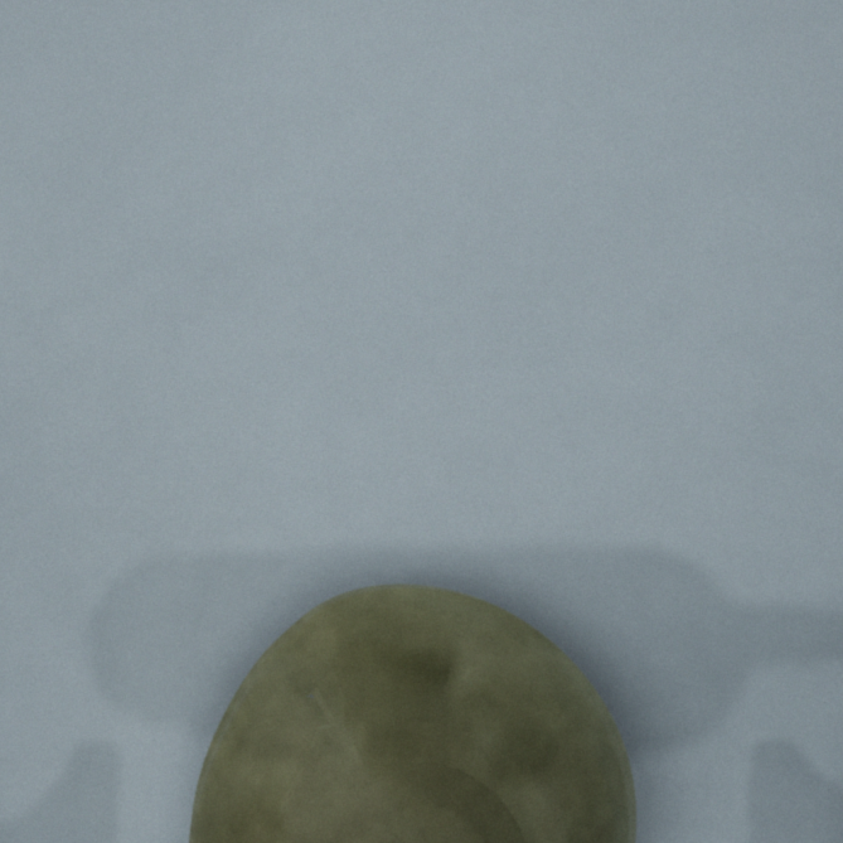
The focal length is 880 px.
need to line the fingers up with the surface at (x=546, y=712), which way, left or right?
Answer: right
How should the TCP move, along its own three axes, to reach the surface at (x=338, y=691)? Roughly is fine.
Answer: left 1 cm, up 1 cm, forward 1 cm
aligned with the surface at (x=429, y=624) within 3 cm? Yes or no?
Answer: yes
